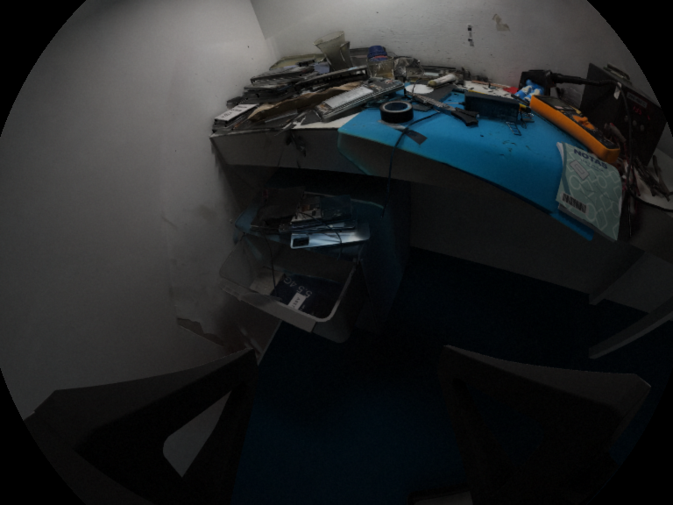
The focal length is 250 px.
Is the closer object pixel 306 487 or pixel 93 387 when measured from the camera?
pixel 93 387

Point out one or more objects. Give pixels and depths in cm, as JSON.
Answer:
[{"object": "brown paper", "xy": [319, 96], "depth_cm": 41.6}, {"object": "scissors", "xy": [471, 117], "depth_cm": 29.2}, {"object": "blue work mat", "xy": [494, 152], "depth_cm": 25.5}, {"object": "orange multimeter", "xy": [591, 143], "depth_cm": 19.6}, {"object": "translucent jar", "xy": [376, 70], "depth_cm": 44.3}]

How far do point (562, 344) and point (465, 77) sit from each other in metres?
1.03

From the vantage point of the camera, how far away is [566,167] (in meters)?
0.20

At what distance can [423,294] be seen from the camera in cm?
95.3

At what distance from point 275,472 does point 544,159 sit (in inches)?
45.91

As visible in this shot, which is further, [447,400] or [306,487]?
[306,487]

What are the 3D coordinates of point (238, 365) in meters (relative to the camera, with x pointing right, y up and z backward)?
(-0.033, -0.038, -0.071)

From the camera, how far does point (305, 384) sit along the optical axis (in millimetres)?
847

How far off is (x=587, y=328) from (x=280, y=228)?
1.29m

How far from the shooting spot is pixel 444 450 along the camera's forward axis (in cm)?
59.0

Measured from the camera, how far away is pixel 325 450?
681mm

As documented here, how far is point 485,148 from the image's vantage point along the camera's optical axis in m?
0.26

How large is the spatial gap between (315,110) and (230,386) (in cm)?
46.8

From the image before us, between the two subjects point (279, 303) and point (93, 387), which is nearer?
point (93, 387)

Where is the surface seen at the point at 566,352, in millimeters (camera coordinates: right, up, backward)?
(939, -406, -625)

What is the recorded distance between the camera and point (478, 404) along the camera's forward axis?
0.65m

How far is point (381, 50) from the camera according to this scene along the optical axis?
43.0cm
